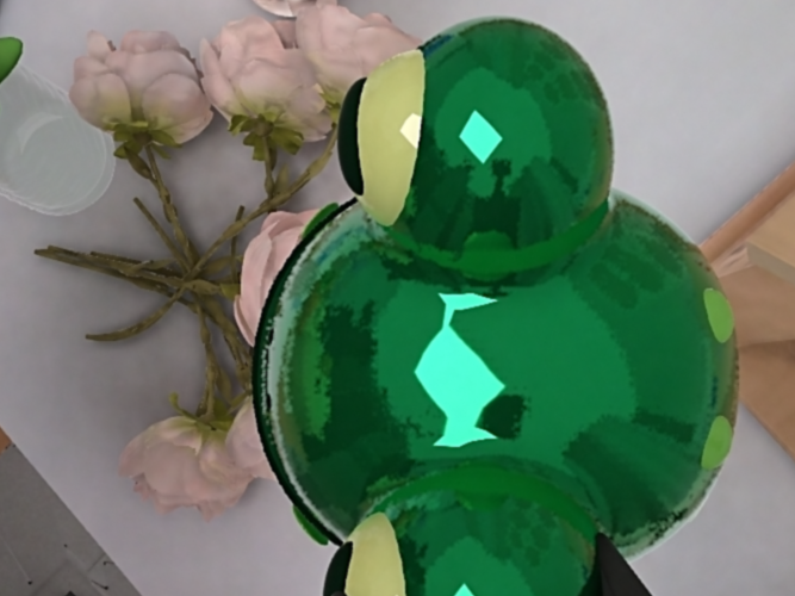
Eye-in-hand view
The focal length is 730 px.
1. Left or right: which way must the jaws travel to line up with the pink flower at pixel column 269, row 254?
Left
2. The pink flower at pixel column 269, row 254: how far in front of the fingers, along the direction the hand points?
26.1 cm
